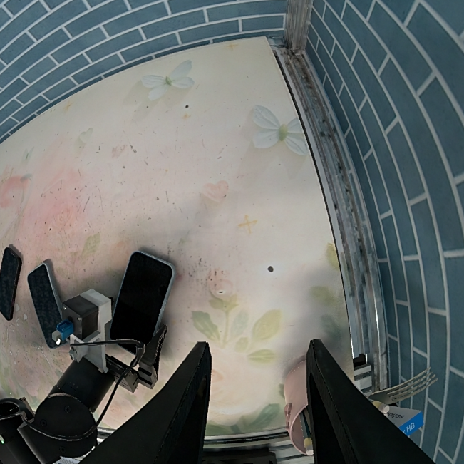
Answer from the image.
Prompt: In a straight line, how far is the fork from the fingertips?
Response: 6.9 inches

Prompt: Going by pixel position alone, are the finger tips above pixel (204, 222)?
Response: No

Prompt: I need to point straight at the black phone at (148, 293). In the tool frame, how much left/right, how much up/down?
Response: Left: 5.7 inches, down: 5.0 inches

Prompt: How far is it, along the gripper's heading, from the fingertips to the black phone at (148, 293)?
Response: 6.9 inches

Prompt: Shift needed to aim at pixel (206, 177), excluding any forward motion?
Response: Left: 2.8 inches, up: 0.2 inches

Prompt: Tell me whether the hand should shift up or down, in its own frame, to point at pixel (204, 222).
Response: Down

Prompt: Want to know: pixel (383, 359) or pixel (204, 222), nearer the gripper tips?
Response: Pixel (204, 222)

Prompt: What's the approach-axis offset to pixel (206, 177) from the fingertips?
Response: 11.0 inches

